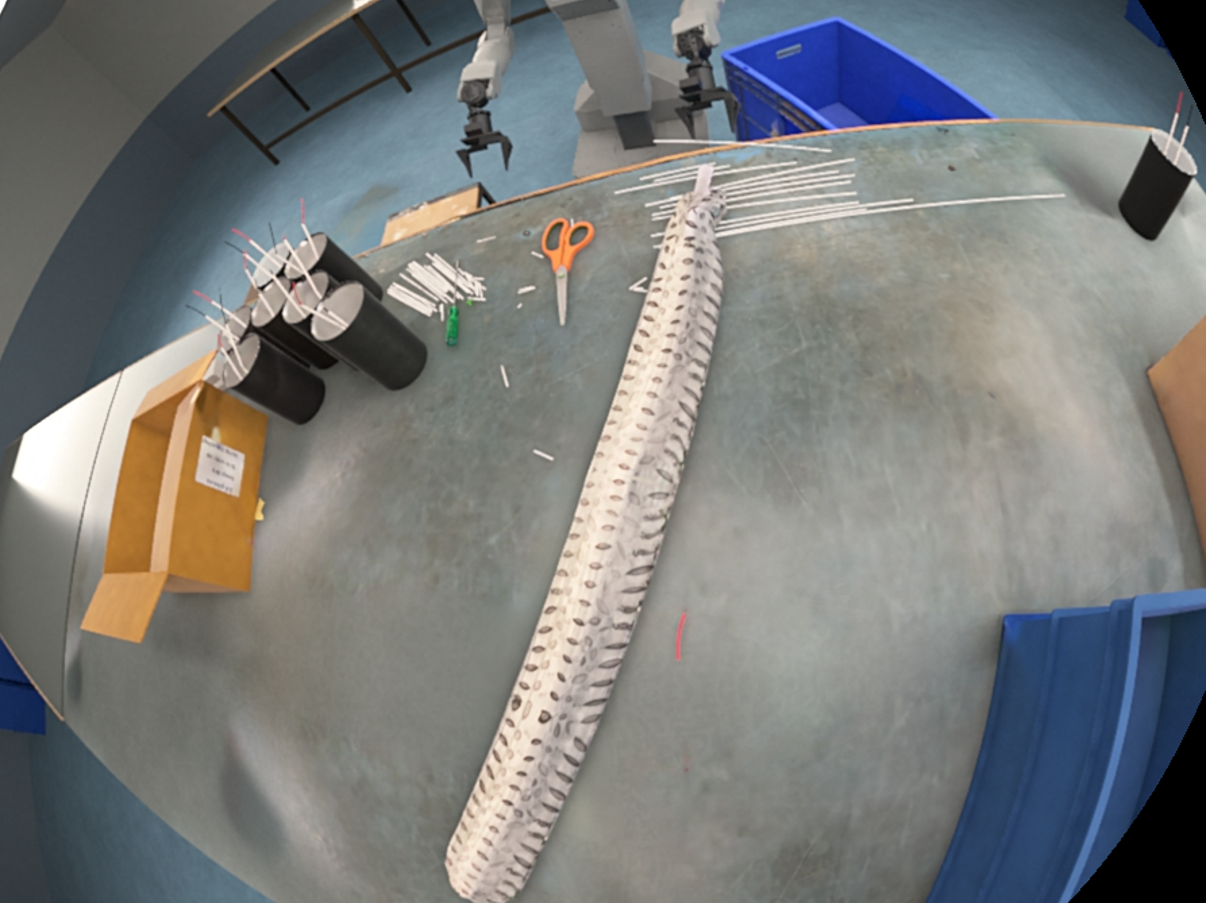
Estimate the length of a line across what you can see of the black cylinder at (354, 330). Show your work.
Actual span ≈ 9.2 cm
Edge pixels: (335, 353), (380, 302)
Span in pixels = sqrt((380 - 335)^2 + (353 - 302)^2) = 68 px
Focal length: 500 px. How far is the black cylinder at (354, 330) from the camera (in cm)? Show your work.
Distance = focal length * actual span / span in pixels = 500 * 9.2 / 68 = 67.6 cm
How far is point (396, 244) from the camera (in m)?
0.91
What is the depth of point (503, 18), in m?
1.24
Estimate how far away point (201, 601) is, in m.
0.75
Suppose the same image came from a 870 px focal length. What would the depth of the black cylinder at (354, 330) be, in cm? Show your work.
Distance = focal length * actual span / span in pixels = 870 * 9.2 / 68 = 117.7 cm
